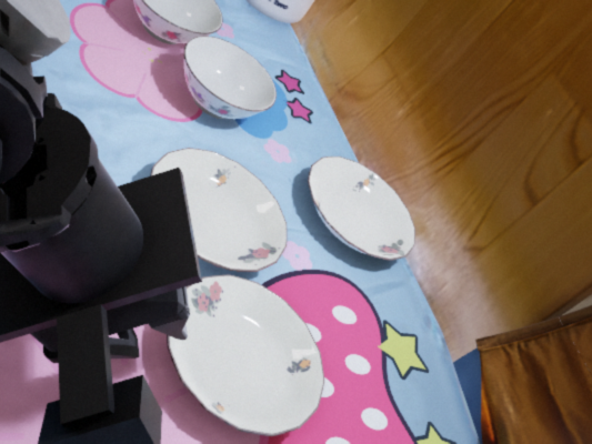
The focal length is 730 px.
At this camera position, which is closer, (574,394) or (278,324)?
(278,324)

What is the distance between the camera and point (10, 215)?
279 mm

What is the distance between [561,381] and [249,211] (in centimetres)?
28.7

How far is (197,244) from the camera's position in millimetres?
520

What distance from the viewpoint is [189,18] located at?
2.273 feet

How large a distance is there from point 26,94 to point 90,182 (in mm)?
66

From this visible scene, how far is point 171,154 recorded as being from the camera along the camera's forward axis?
0.543 meters

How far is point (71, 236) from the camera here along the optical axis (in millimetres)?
292

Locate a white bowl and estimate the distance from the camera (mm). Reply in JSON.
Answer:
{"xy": [219, 92], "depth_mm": 653}

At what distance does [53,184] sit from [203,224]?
259mm

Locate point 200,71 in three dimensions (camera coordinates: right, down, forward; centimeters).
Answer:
(-8.5, -13.5, 64.9)

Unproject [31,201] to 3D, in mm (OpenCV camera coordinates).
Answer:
(-102, -8, 278)

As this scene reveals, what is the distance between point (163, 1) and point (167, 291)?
438mm

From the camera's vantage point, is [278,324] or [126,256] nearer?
[126,256]

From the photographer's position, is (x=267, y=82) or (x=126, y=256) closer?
(x=126, y=256)

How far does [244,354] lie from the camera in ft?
1.580

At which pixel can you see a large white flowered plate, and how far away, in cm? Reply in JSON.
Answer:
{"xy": [223, 360], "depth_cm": 46.9}

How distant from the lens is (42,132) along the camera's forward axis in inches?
11.71

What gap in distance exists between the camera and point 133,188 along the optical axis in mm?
359

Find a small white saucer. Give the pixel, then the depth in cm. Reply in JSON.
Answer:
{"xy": [341, 188], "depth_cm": 66.8}
